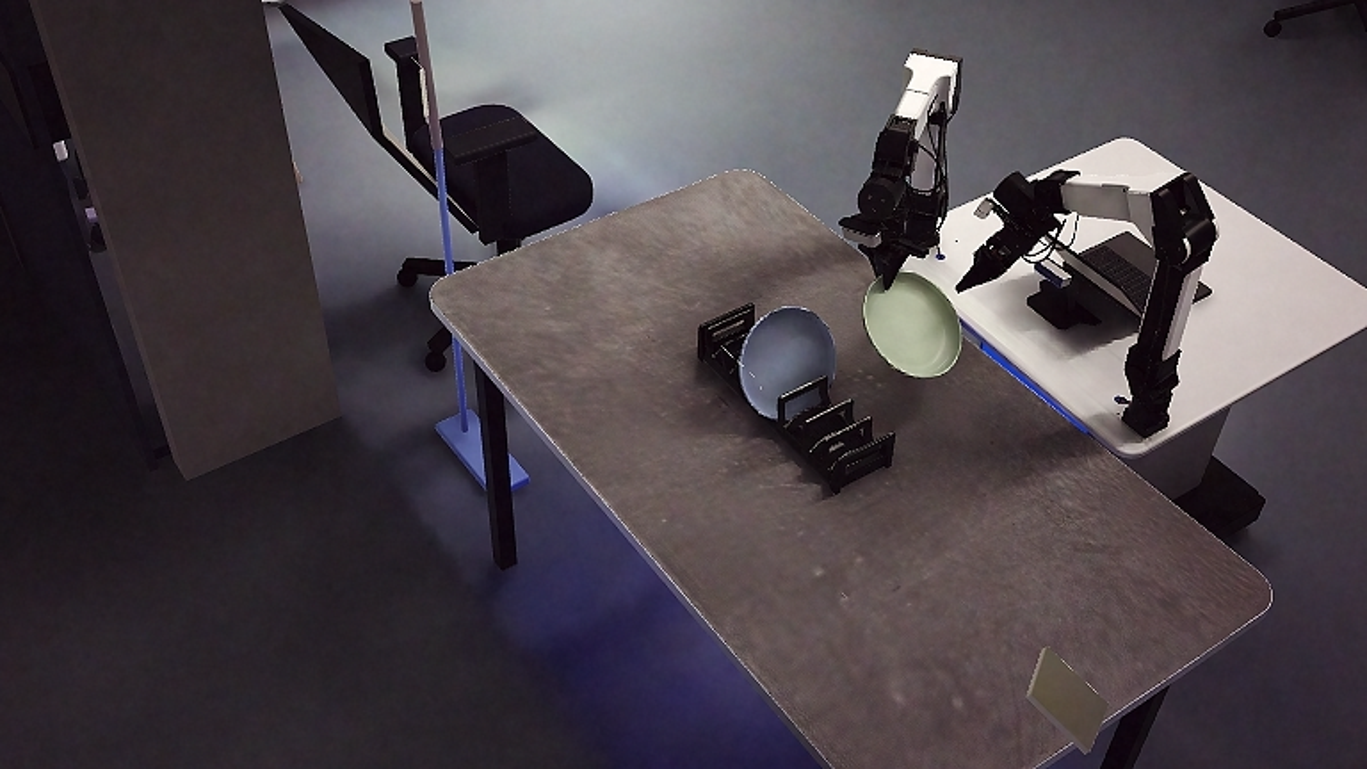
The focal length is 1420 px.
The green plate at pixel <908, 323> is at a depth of 2.4 m.
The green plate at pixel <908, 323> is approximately 0.2 m in width.
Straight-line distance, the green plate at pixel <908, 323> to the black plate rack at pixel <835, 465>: 0.3 m.
